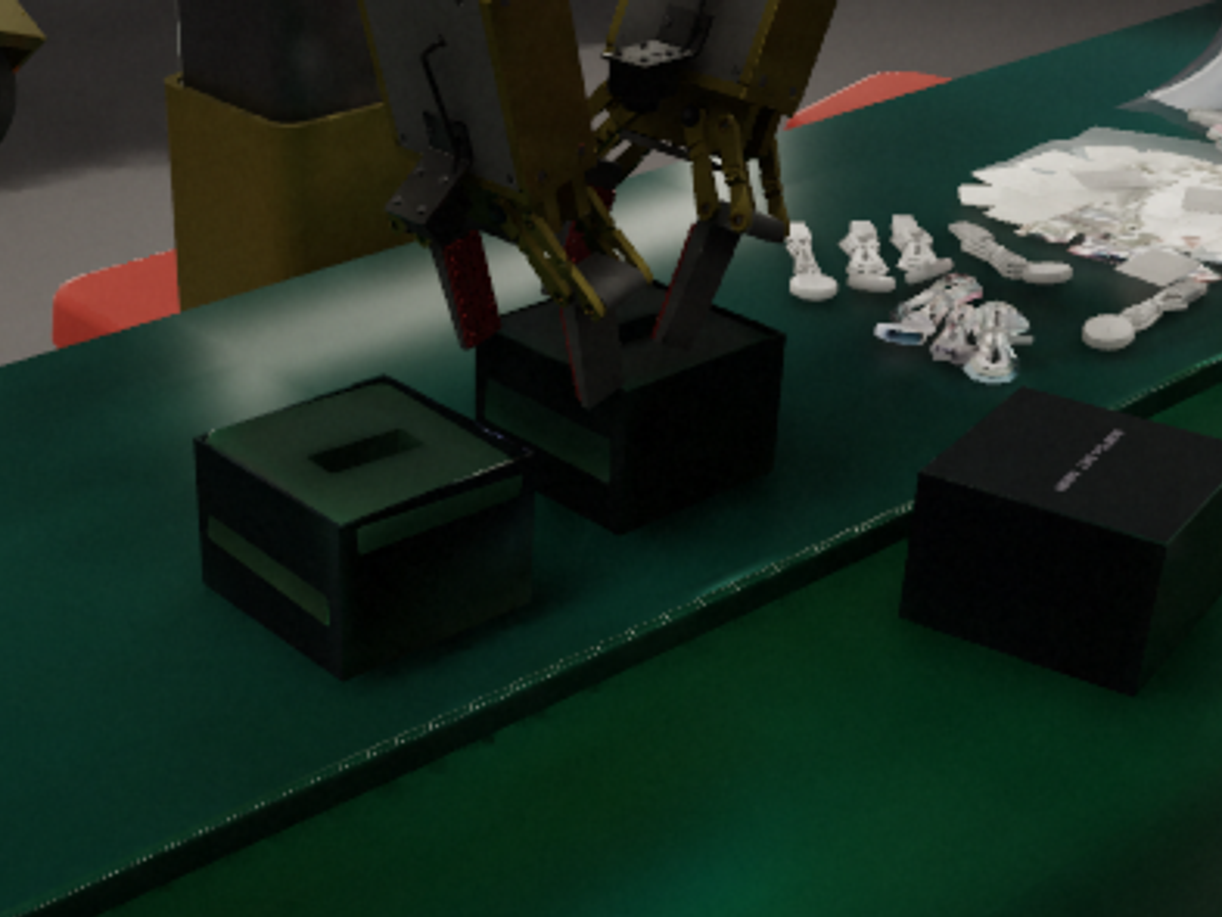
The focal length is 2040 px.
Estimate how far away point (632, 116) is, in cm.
95.6
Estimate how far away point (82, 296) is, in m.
1.962
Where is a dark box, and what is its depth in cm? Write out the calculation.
Pixel: (368, 595)
Endpoints: (202, 582), (534, 469)
Apparent size = sqrt((534 - 202)^2 + (582 - 469)^2) = 351 px
Real size ≈ 16.0 cm
Depth = focal length * real size / apparent size = 2040 * 16.0 / 351 = 93.0 cm
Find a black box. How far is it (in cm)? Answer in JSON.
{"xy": [1036, 548], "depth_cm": 86.8}
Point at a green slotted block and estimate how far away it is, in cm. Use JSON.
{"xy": [402, 455], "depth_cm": 88.4}
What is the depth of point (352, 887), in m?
0.768
